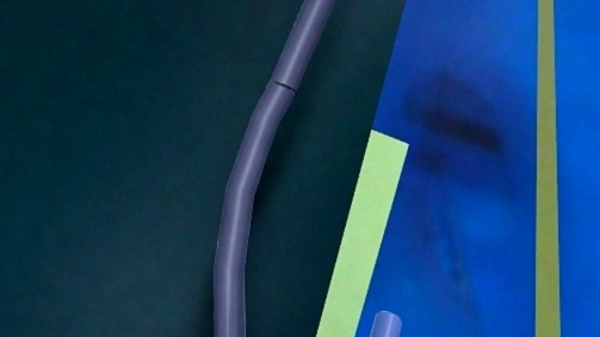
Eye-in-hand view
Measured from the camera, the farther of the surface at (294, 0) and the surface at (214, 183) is the surface at (294, 0).
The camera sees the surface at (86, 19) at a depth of 10 inches.
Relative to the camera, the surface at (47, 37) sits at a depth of 10 inches.
